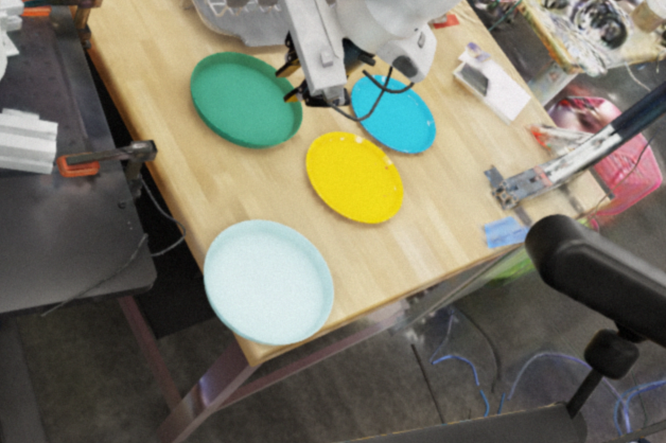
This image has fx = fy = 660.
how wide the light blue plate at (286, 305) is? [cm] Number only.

18.5

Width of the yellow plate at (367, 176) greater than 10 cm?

yes

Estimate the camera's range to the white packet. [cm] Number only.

138.8

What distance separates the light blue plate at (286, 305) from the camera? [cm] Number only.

89.8

